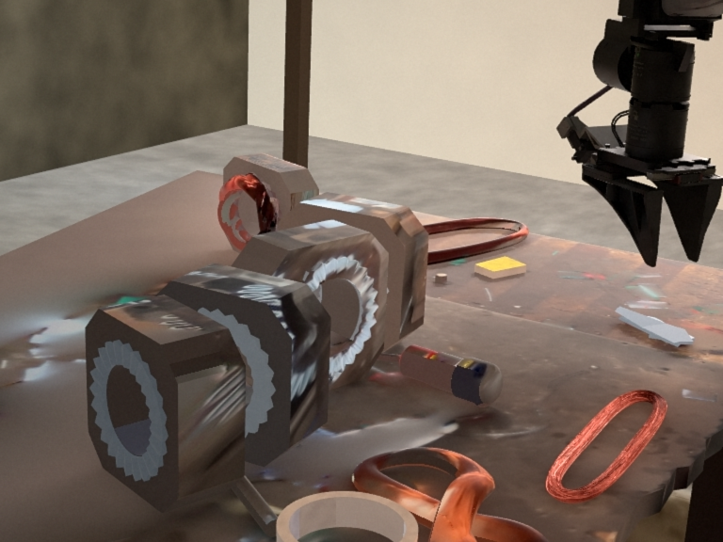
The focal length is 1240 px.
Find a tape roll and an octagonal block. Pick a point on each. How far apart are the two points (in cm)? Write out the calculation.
Tape roll: at (353, 502), depth ≈ 85.7 cm
Octagonal block: at (179, 388), depth ≈ 82.5 cm
Gap across the image ≈ 14.2 cm
Depth gap = 85.7 - 82.5 = 3.2 cm
Straight-line distance = sqrt(gap across the image^2 + depth gap^2) = sqrt(14.2^2 + 3.2^2) = 14.6 cm
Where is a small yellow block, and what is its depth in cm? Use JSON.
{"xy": [504, 263], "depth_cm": 143.3}
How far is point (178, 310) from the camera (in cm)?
89.4
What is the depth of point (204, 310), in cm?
93.2
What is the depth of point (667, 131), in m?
1.195
